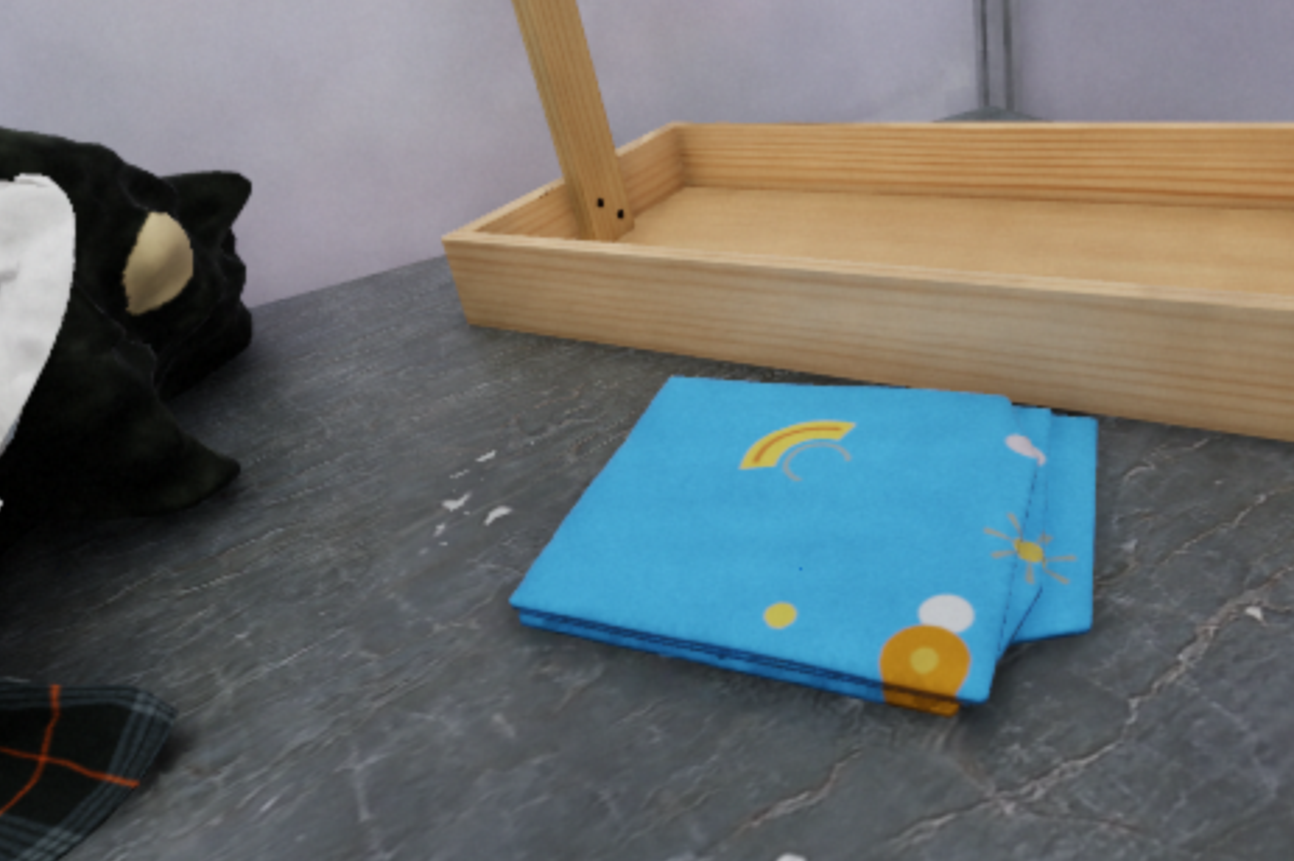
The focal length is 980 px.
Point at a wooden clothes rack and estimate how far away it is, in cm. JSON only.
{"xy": [926, 244], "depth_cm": 57.2}
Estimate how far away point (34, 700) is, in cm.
29.7
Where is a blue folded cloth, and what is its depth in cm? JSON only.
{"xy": [870, 546], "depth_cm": 32.7}
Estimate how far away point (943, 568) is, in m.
0.312
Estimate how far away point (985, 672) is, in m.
0.276
